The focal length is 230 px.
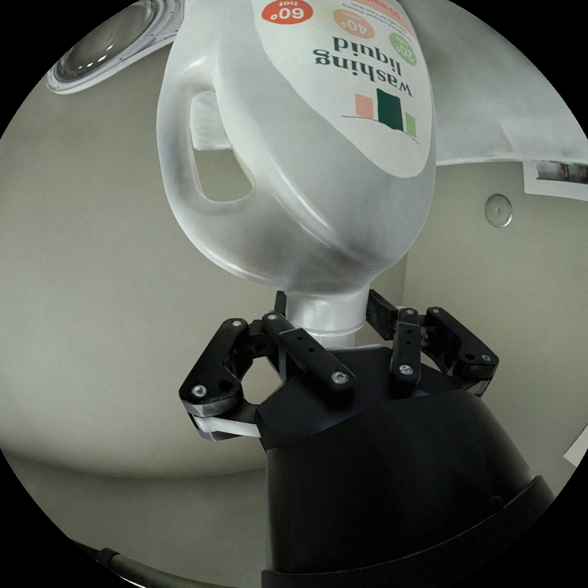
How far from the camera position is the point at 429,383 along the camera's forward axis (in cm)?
7.3

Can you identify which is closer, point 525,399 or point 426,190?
point 426,190

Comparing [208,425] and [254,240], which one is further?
[254,240]

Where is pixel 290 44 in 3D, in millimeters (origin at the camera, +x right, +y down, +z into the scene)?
(-2, -118, 62)

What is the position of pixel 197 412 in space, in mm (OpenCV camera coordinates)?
(-33, 41, 67)

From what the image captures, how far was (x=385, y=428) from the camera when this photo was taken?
3.6cm

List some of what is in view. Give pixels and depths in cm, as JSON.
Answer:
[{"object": "white detergent bottle", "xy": [299, 109], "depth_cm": 7.6}]

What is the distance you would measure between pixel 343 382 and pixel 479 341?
80mm

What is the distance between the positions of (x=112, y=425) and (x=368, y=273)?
1172mm

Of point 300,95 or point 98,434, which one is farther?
point 98,434

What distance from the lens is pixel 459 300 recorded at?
67.1cm

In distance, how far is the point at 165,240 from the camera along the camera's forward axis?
1.936 ft

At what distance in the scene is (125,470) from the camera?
75.1 cm

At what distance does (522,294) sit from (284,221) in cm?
74.3

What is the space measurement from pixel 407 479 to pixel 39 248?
3.214 feet

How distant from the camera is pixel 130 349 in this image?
2.080 ft

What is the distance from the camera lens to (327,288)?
0.119 meters

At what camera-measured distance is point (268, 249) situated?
107mm
